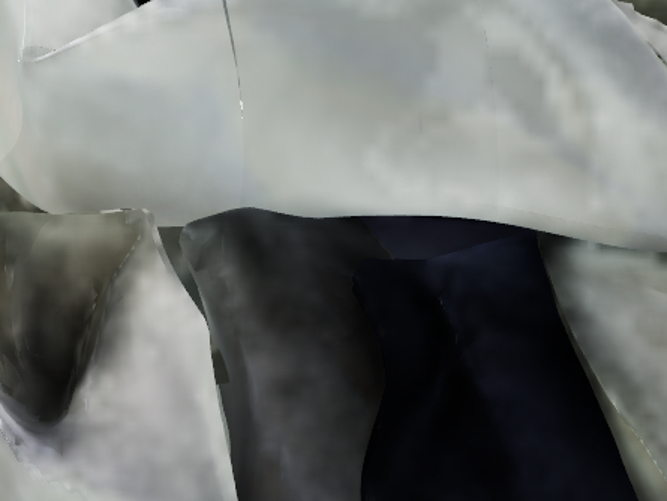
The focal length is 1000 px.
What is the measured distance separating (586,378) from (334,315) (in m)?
0.03

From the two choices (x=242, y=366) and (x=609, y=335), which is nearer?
(x=609, y=335)

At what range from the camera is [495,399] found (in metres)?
0.10

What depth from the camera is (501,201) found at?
120mm

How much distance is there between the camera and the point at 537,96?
11.5 cm

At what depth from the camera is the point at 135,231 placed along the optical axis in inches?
4.76

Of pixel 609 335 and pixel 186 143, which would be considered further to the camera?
pixel 186 143

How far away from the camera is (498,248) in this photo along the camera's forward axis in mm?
126

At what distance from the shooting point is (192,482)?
0.12 m

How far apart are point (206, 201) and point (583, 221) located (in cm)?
4.8

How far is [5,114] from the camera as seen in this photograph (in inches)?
5.80

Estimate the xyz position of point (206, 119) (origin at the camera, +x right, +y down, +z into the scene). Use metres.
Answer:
(-0.016, -0.016, 0.123)

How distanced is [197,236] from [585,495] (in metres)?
0.06

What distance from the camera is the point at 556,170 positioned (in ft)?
0.38

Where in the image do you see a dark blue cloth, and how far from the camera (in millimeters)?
[510,489], 102 millimeters

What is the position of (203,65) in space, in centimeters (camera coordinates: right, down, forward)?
(-1.5, -2.2, 11.7)

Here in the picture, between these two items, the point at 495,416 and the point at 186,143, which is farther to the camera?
the point at 186,143
